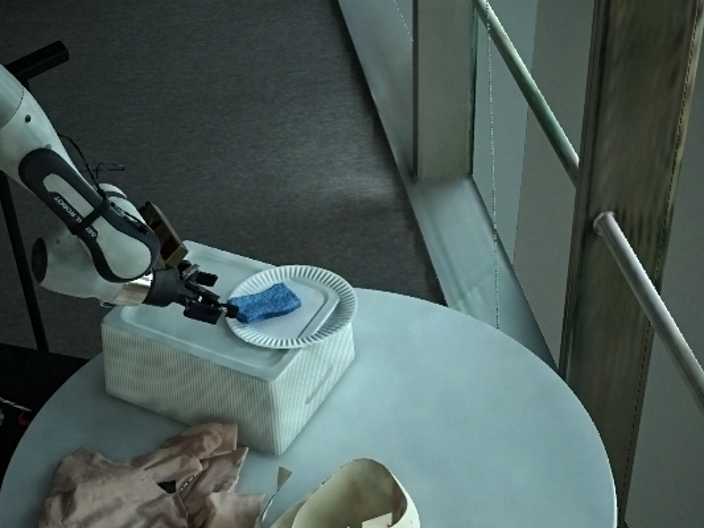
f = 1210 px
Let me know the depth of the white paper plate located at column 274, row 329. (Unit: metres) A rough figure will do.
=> 2.1 m
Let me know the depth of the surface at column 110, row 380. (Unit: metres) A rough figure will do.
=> 2.2 m
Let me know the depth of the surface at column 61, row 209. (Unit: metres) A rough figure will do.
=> 1.7 m
